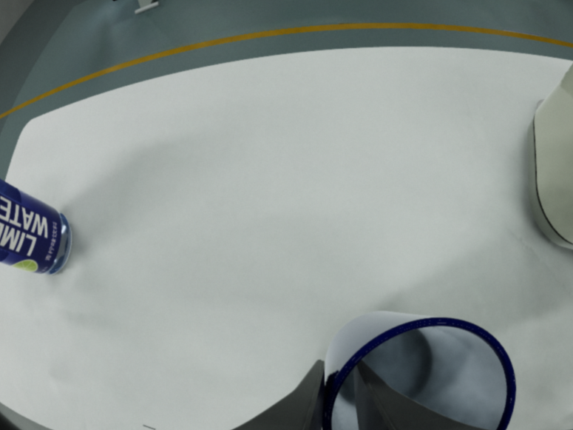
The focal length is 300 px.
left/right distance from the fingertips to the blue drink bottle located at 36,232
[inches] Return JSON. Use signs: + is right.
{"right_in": -10.4}

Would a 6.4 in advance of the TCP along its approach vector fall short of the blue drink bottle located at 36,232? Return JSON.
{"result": false}

